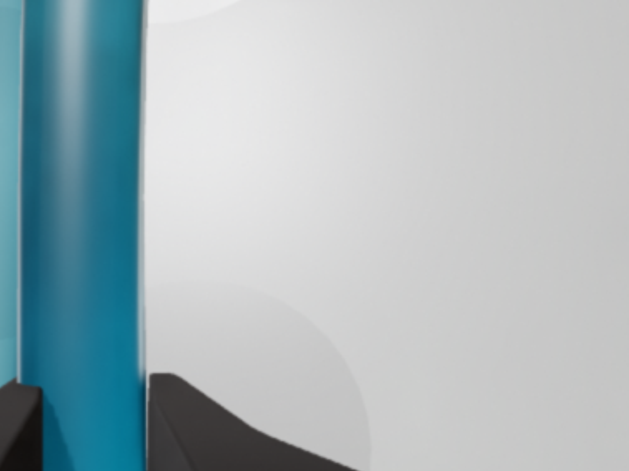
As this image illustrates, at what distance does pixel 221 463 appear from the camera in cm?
11.8

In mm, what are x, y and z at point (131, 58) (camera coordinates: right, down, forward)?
(-17, -16, 154)

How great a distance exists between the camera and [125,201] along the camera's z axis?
0.15 metres

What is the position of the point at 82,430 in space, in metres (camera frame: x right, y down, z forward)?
(-0.022, 0.018, 0.154)

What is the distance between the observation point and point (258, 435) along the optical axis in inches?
5.11

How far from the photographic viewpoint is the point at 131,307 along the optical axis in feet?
0.51

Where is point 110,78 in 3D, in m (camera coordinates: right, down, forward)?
(-0.019, -0.015, 0.154)

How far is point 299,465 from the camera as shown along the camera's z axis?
11.8cm

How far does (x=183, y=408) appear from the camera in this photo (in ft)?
0.47

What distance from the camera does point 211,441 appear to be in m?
0.13

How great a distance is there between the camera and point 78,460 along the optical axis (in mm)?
154

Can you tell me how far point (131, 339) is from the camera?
155mm
